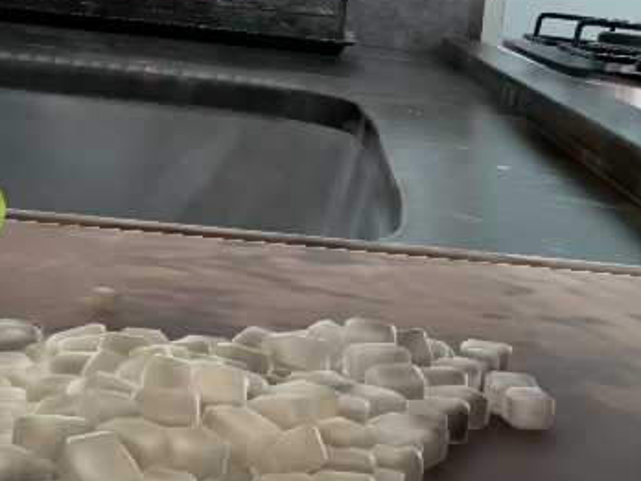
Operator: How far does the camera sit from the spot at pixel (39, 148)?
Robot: 91.5 cm
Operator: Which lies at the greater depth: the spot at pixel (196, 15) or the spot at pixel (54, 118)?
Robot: the spot at pixel (196, 15)
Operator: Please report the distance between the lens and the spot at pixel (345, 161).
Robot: 84.5 cm
